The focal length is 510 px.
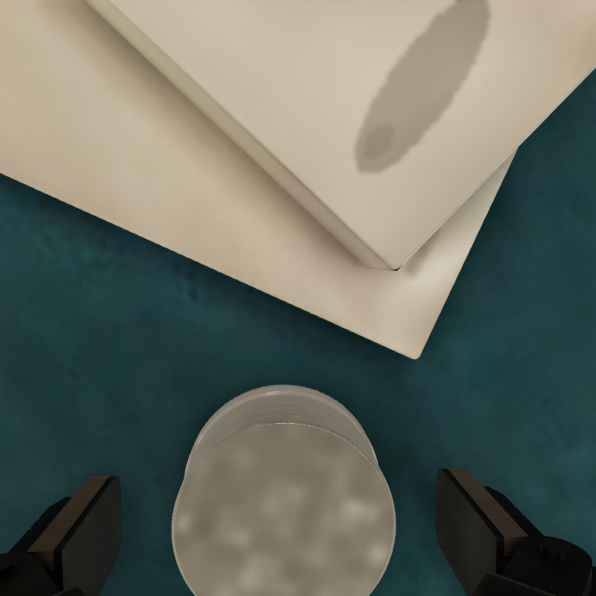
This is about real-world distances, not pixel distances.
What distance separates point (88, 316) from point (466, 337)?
0.12 m

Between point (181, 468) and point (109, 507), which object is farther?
point (181, 468)

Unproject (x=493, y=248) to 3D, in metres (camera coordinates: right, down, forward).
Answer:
(0.061, -0.015, 0.160)

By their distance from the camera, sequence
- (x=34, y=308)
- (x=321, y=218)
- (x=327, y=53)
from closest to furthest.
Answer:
(x=327, y=53) → (x=321, y=218) → (x=34, y=308)

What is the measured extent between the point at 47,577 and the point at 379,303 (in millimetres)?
91

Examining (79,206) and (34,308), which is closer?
(79,206)

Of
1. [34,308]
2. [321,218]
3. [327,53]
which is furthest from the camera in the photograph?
[34,308]

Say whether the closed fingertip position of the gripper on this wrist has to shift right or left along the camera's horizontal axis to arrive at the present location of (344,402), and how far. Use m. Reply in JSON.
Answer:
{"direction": "right", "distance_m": 0.020}

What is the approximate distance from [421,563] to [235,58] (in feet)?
0.52

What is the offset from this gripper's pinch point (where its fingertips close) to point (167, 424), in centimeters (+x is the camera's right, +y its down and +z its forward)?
(-3.6, -1.6, 1.6)

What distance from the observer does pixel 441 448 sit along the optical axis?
16.4 cm

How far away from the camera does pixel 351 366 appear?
161 millimetres

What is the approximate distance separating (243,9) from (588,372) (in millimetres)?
148

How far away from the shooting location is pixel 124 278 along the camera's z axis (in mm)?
155

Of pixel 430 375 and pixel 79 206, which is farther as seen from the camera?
pixel 430 375

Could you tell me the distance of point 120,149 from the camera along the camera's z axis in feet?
0.41

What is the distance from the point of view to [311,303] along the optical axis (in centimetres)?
13.2

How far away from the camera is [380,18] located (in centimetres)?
9.9

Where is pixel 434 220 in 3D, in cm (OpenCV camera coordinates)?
(2.7, -1.6, 10.2)

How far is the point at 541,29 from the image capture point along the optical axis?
101 mm

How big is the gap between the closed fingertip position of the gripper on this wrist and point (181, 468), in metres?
0.04

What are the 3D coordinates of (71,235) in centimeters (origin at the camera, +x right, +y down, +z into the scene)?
(-6.8, -1.9, 15.3)

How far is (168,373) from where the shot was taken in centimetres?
15.8

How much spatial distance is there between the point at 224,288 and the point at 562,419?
0.12 metres

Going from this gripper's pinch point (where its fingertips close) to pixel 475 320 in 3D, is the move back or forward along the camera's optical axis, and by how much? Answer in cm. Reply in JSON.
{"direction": "forward", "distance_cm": 1.9}

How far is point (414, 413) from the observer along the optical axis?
16.3 cm

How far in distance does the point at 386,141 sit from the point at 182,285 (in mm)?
81
